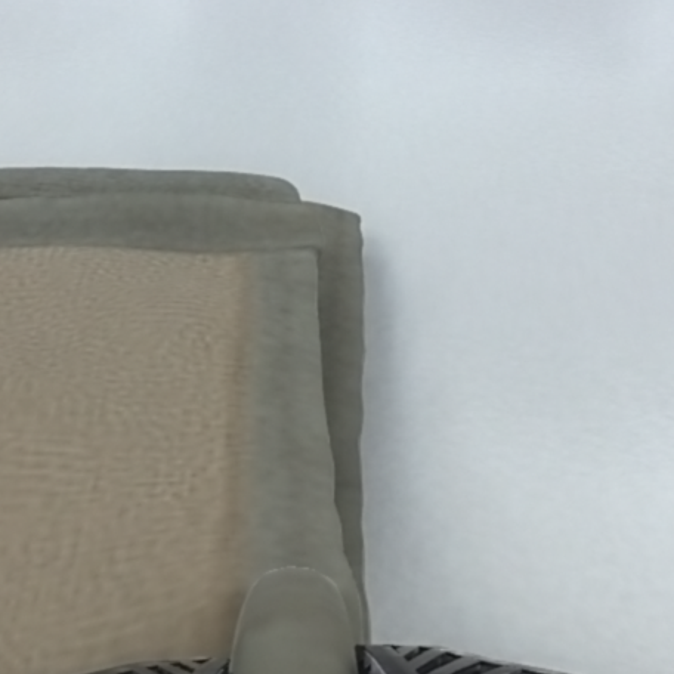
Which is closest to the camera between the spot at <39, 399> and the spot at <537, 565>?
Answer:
The spot at <39, 399>
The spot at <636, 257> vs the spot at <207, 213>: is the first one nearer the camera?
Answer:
No
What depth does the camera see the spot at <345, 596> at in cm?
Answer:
9.4 centimetres
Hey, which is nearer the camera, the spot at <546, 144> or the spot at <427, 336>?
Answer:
The spot at <427, 336>
